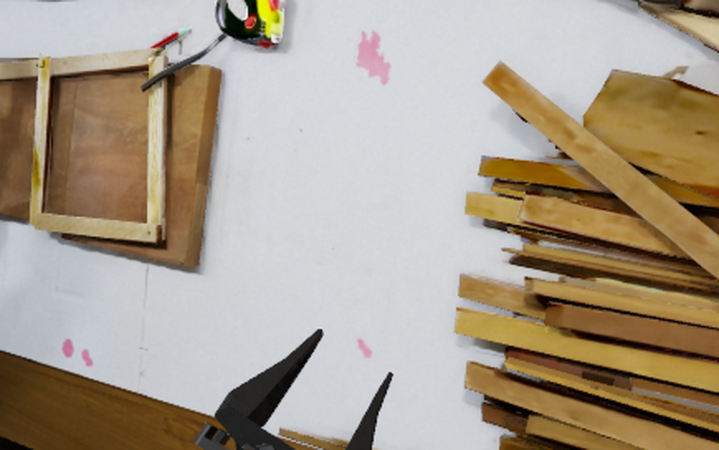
Please tell me the depth of the wooden board located at <713, 161> as seen from the camera.
[a] 40.8 centimeters
[b] 24.2 centimeters
[c] 68.8 centimeters
[d] 116.0 centimeters
a
What's the distance to point <561, 204> from the camera position?
[a] 22.1 centimeters
[b] 102.6 centimeters
[c] 47.7 centimeters
c
Estimate depth: point <549, 419>.
[a] 95.8 centimeters
[b] 47.6 centimeters
b
what depth is point <585, 353> at
[a] 46.4 centimeters
[b] 30.9 centimeters
a
Estimate, in the real 3D scene, the distance from the wooden board located at <713, 161> to point <561, 204>.
[a] 5.6 centimeters
[b] 2.8 centimeters
[c] 11.2 centimeters
c
What distance separates point <709, 287> from the camera?
[a] 12.9 centimeters
[b] 80.4 centimeters
[c] 23.7 centimeters
[d] 43.7 centimeters
d
Now find how far point <709, 287> is from point <647, 373>.
[a] 3.7 centimeters
[b] 7.9 centimeters
[c] 16.7 centimeters
[d] 1.8 centimeters
b
